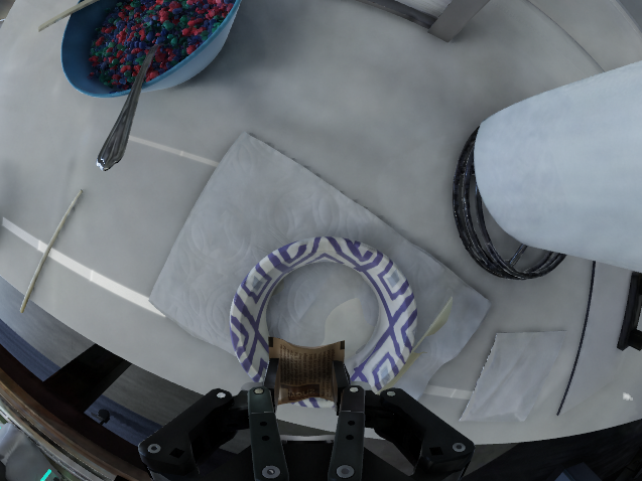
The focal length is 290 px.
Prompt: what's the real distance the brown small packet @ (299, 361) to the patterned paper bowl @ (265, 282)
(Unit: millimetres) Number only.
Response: 69

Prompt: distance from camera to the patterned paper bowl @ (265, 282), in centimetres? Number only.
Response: 21.3

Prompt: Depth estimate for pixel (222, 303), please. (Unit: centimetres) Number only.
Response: 23.8

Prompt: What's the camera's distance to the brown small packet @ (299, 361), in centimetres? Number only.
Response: 16.9

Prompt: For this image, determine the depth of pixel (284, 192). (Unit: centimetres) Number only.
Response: 23.0

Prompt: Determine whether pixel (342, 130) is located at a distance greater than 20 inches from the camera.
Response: No

